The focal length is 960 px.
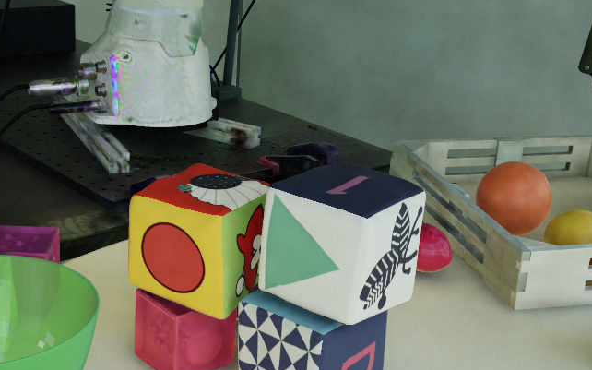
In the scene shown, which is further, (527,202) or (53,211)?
(53,211)

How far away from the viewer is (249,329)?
0.644 metres

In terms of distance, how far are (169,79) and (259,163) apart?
0.154m

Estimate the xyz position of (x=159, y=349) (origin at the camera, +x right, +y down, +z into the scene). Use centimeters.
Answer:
(-9.9, 11.9, 68.9)

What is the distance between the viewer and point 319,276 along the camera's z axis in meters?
0.602

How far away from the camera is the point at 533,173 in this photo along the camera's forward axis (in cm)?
93.8

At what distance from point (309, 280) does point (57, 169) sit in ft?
2.008

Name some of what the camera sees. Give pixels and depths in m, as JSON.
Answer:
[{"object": "patterned cube", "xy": [328, 268], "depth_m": 0.597}]

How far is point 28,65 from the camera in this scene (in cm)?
168.2

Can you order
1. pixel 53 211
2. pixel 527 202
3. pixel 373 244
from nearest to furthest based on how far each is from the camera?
pixel 373 244 < pixel 527 202 < pixel 53 211

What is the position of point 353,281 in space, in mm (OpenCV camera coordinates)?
(35, 59, 590)

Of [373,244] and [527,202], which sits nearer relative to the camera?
[373,244]

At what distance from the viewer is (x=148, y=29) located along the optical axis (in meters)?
1.158

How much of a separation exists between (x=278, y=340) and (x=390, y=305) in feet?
0.250

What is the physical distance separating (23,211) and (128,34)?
0.266 m

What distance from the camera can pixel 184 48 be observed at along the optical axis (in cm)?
118.1

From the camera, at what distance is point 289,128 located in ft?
4.664

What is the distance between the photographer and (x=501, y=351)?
0.756 metres
